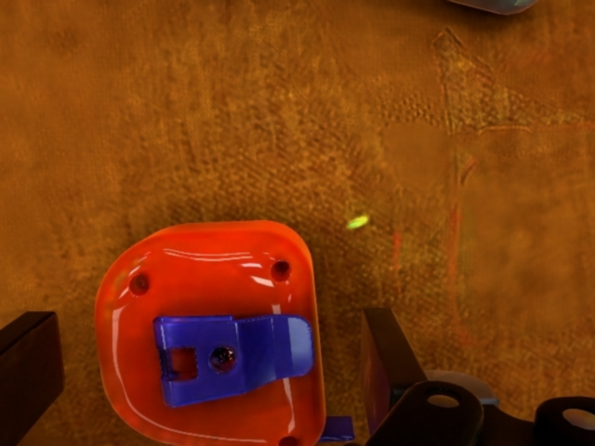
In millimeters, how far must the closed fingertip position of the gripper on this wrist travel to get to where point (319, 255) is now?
35

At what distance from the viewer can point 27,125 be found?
136mm

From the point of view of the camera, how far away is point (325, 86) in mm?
133

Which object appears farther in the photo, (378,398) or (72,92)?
(72,92)

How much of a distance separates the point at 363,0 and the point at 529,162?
63 mm

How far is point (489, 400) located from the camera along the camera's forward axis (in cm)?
8.3

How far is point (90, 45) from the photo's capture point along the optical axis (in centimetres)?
13.3

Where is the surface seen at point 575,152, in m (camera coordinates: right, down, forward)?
(0.077, -0.019, 0.135)

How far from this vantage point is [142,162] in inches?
5.40

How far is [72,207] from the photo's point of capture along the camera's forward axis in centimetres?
14.0

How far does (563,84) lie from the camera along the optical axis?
0.435ft

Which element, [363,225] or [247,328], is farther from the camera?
[363,225]

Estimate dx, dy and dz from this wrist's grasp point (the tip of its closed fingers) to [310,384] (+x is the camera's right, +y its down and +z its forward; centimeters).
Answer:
(2.3, 0.8, -1.6)

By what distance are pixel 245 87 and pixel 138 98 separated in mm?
29

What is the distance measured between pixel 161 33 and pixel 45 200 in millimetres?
57

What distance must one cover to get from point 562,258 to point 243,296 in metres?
0.094

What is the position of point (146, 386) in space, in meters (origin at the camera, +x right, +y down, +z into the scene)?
(-0.034, 0.037, 0.110)

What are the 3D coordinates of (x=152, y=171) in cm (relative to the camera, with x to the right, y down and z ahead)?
(-4.1, -1.4, 13.7)

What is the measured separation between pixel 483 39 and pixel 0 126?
134 millimetres

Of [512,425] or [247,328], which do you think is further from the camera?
[247,328]

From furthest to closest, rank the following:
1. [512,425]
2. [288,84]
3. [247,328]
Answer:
1. [288,84]
2. [247,328]
3. [512,425]

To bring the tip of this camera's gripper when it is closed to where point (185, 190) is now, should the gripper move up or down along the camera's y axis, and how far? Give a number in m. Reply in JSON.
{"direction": "up", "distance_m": 0.038}

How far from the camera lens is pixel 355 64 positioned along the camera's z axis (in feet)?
0.434

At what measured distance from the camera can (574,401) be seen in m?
0.072

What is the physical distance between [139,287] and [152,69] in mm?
61

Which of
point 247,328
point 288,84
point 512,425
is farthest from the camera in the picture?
point 288,84

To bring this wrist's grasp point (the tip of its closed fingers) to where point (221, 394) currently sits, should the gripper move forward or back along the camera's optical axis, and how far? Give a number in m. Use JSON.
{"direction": "back", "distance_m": 0.024}
